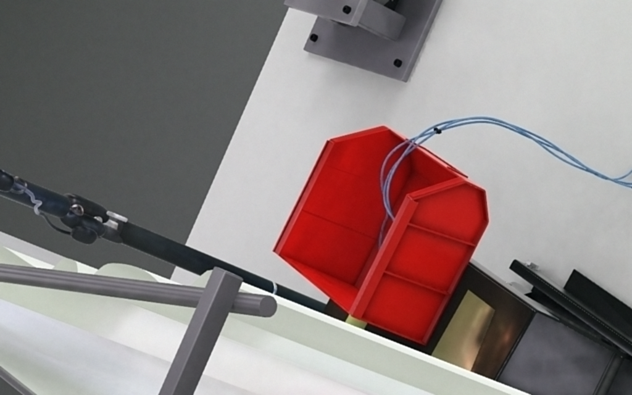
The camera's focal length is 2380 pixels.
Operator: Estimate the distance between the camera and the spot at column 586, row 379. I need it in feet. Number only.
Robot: 10.7
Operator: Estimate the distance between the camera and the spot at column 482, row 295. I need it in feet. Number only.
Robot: 10.0
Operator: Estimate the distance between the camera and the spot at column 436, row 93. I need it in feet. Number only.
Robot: 12.4
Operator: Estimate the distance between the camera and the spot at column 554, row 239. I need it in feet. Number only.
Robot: 11.3
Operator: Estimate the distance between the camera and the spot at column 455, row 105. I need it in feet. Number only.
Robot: 12.3
